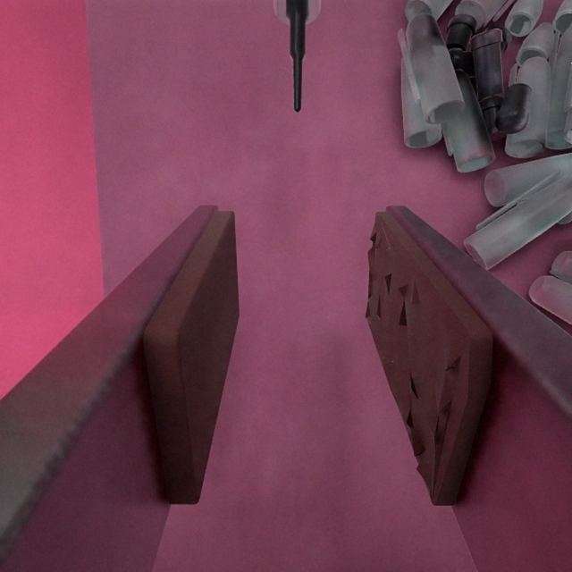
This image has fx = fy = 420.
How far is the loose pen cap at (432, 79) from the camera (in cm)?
11.9
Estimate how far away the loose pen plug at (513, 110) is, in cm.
11.5
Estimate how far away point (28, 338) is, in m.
0.129
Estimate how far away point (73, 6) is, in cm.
14.6
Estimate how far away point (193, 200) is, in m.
0.131
